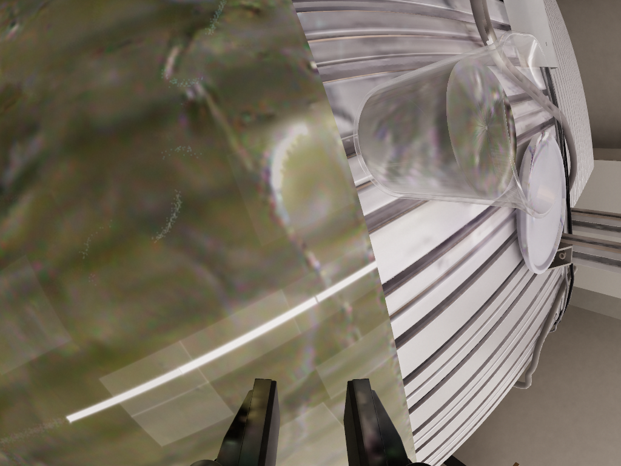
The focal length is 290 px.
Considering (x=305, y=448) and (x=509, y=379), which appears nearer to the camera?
(x=305, y=448)

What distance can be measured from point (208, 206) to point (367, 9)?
15.4 cm

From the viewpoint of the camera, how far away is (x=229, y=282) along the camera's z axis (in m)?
0.12

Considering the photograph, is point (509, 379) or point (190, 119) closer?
point (190, 119)

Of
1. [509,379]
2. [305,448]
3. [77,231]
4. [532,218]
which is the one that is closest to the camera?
[77,231]

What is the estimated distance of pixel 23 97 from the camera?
6.6 centimetres

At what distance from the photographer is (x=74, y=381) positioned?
8.9cm

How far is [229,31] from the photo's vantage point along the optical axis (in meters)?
0.10

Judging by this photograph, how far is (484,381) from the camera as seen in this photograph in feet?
0.83

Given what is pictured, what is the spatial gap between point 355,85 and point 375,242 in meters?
0.08

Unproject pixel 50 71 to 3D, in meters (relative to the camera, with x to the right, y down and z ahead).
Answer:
(-0.105, -0.065, 0.070)

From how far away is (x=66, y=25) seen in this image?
0.07 m

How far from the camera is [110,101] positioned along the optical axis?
86 mm

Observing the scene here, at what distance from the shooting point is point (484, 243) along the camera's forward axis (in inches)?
8.00

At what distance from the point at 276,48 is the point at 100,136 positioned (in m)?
0.08

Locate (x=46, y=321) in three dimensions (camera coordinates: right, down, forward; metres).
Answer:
(-0.112, 0.038, 0.083)

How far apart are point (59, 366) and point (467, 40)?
1.081 ft
